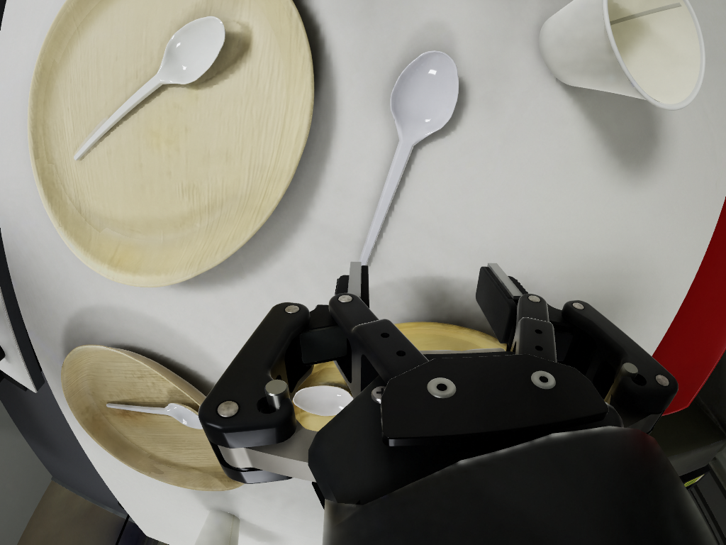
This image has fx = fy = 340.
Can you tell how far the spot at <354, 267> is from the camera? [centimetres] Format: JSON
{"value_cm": 15.3}

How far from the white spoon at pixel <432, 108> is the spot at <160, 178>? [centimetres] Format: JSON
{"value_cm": 18.8}

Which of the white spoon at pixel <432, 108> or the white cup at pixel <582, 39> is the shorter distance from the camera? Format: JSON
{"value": "white cup"}

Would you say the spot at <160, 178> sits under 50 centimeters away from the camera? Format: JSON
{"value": true}

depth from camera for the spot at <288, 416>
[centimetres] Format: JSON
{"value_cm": 7.3}

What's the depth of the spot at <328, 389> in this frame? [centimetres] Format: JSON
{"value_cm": 27.9}

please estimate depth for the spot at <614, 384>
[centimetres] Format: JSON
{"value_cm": 8.2}

